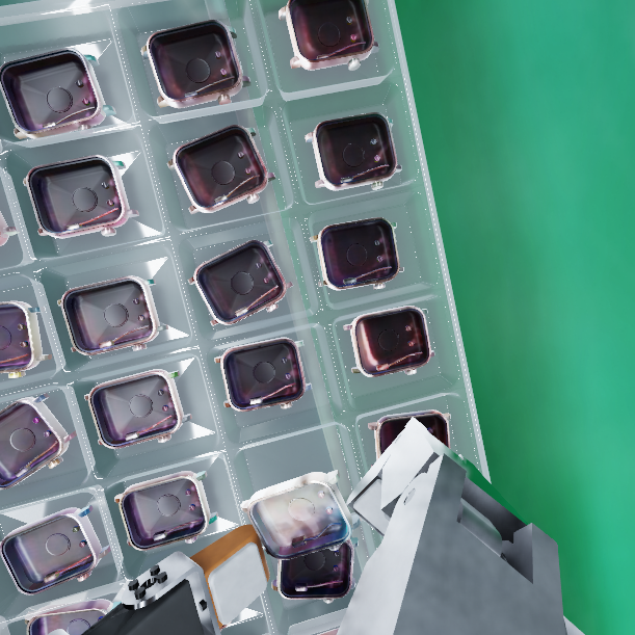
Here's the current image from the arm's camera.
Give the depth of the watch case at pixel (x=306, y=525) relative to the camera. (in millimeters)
172 millimeters
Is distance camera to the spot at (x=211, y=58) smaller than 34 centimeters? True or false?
True
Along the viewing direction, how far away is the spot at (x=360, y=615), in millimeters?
67 millimeters
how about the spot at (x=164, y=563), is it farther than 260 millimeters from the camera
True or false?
False
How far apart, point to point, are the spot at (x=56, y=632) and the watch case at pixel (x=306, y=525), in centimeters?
10.0 centimeters
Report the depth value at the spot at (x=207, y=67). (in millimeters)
194 millimeters
